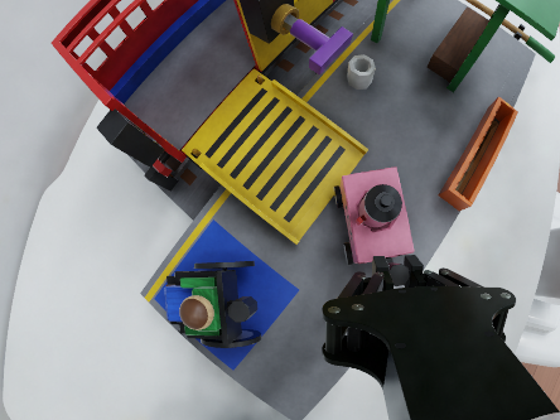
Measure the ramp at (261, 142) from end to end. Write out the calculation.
Physical span ≈ 12.4 cm
Opposite edges: (217, 108), (332, 197)
Apparent span = √((332 - 217)² + (197 - 108)²) = 145 px
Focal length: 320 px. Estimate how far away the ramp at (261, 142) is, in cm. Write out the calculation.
Distance from the camera = focal length × physical span / apparent span = 320 × 12.4 / 145 = 27.4 cm
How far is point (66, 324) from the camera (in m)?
0.265
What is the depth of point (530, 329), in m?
0.620
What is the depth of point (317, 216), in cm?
25.2
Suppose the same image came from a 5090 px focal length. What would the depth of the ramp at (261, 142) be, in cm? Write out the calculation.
Distance from the camera = focal length × physical span / apparent span = 5090 × 12.4 / 145 = 435.3 cm
